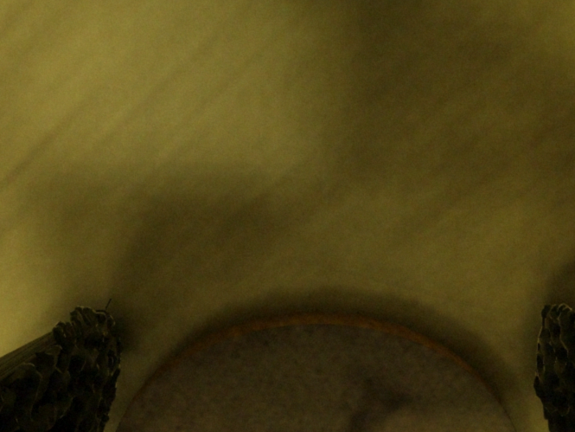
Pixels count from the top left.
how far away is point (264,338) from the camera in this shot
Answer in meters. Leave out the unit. 0.101
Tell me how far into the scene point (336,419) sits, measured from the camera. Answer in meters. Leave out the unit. 0.108
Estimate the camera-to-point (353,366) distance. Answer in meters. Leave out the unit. 0.103
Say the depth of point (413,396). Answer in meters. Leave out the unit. 0.105
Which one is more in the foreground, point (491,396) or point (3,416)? point (3,416)
